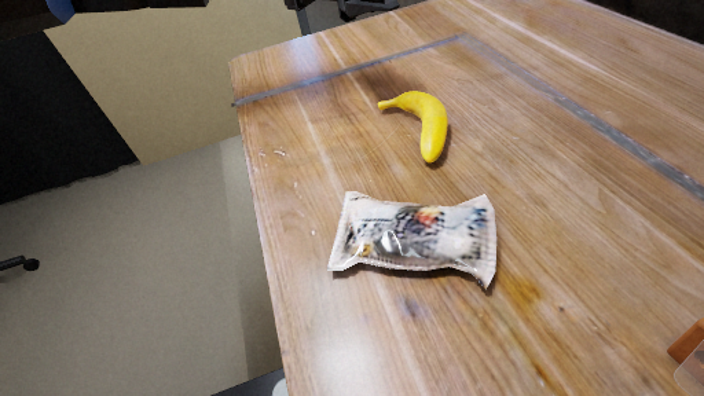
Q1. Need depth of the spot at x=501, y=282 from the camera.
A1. 36.4 cm from the camera.

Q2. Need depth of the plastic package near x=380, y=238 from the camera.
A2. 39.6 cm from the camera.

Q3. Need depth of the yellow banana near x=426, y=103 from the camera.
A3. 53.3 cm from the camera.

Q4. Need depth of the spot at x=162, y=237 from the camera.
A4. 172.8 cm from the camera.

